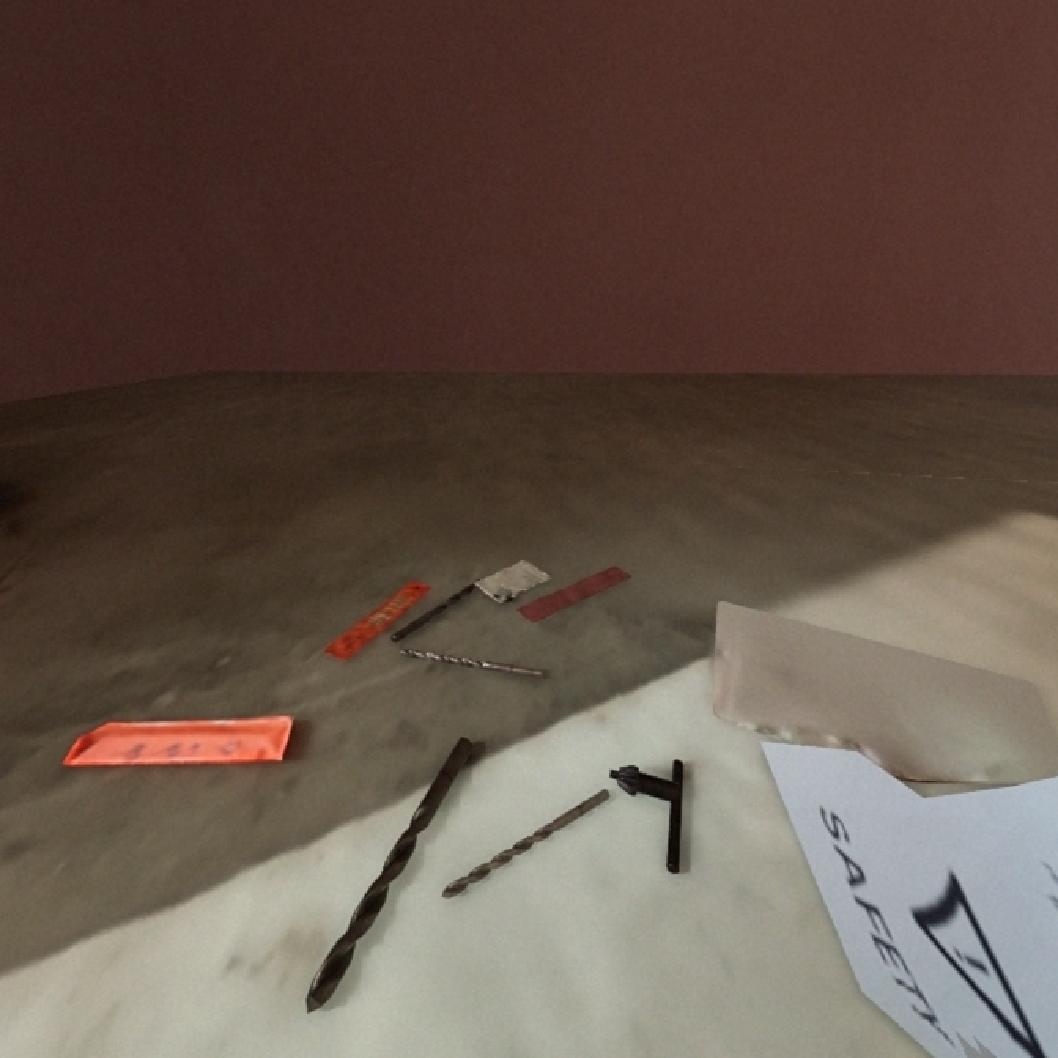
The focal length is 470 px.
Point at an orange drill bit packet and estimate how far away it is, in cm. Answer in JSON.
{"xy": [345, 647], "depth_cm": 35.0}
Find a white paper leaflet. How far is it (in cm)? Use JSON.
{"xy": [937, 901], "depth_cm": 19.3}
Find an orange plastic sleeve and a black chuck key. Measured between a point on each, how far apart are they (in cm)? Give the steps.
Orange plastic sleeve: at (203, 748), depth ≈ 26.8 cm
Black chuck key: at (655, 789), depth ≈ 23.5 cm
Gap in the image plane ≈ 24.9 cm
Depth gap = 26.8 − 23.5 = 3.3 cm
Straight-line distance = √(gap in the image plane² + depth gap²) = √(24.9² + 3.3²) = 25.1 cm
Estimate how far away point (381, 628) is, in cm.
37.1
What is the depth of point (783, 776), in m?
0.244
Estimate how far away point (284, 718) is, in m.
0.283
